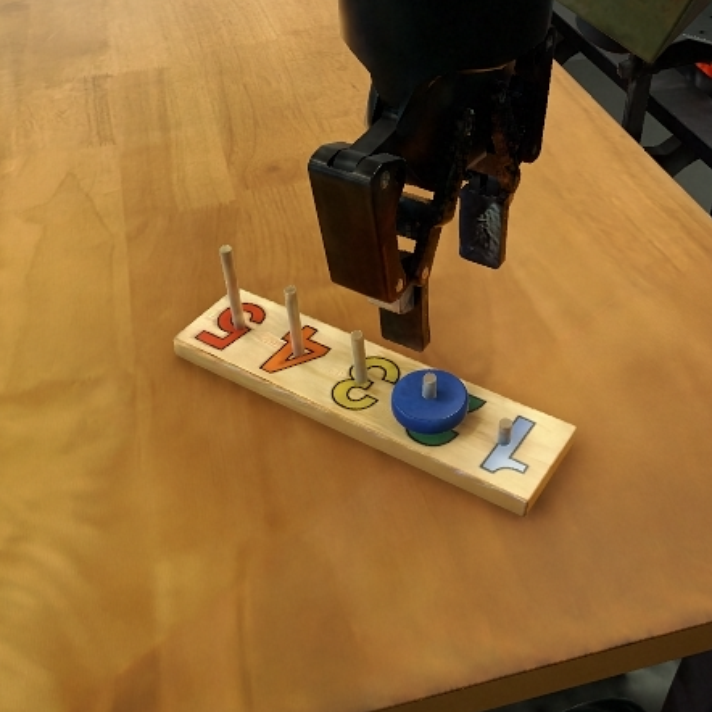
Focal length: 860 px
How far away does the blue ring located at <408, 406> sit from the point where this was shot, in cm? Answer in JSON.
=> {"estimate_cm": 41.4}
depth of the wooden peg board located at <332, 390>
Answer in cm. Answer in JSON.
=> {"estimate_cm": 44.0}
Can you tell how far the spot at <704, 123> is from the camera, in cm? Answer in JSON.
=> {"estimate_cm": 64.6}
